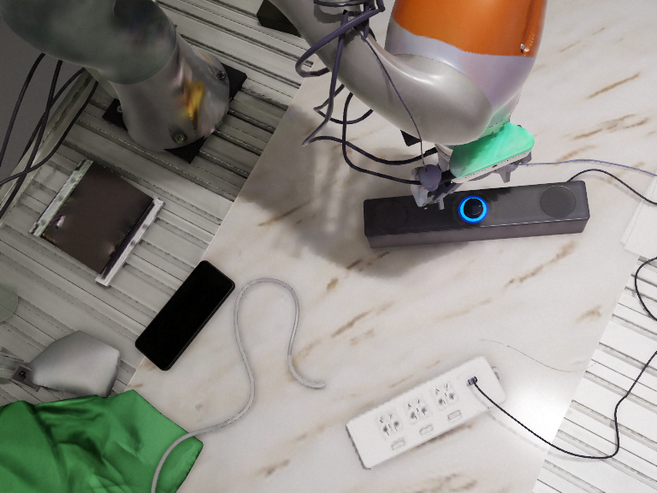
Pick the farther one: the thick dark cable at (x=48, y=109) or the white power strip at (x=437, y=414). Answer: The thick dark cable.
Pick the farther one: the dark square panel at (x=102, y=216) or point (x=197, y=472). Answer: The dark square panel at (x=102, y=216).
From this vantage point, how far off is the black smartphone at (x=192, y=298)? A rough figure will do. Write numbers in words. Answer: One hundred eight centimetres.
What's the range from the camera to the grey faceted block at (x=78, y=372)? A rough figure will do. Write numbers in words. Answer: One hundred six centimetres.
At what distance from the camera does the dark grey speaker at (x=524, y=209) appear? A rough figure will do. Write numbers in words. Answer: Ninety-seven centimetres.
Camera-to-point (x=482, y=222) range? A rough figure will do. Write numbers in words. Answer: Ninety-seven centimetres.
